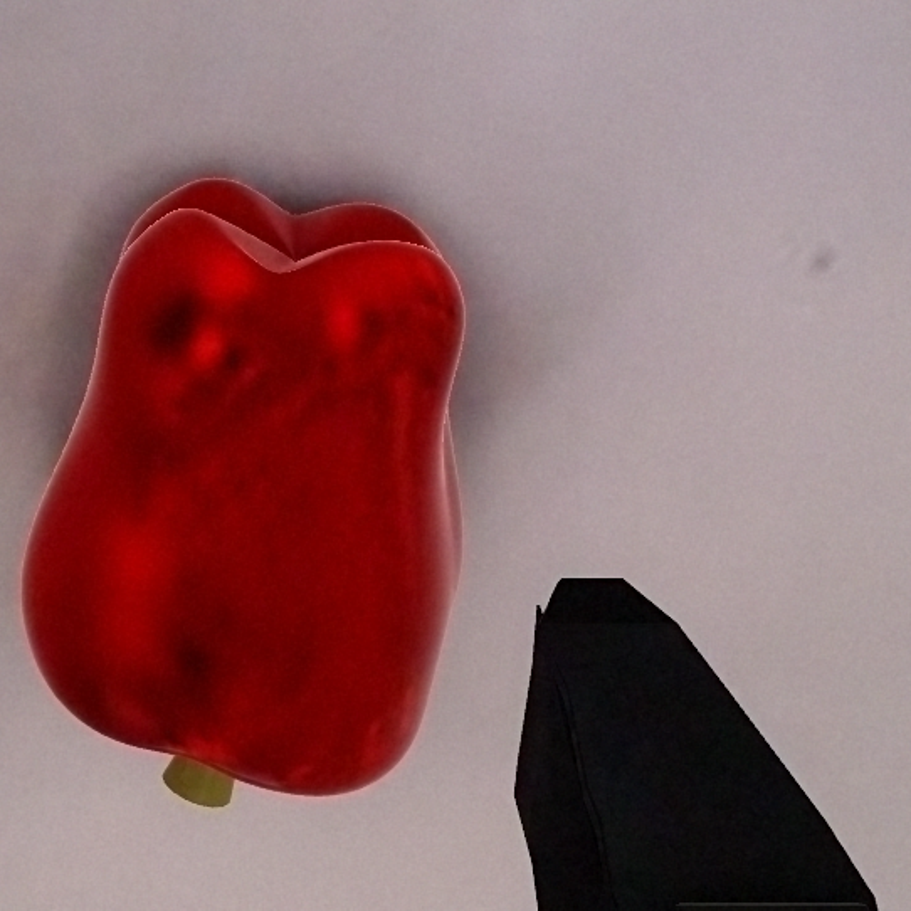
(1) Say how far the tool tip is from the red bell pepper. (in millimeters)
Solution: around 14mm
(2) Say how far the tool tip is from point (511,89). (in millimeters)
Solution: around 69mm
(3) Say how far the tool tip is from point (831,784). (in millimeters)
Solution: around 127mm
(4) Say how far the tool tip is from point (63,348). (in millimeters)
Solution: around 56mm
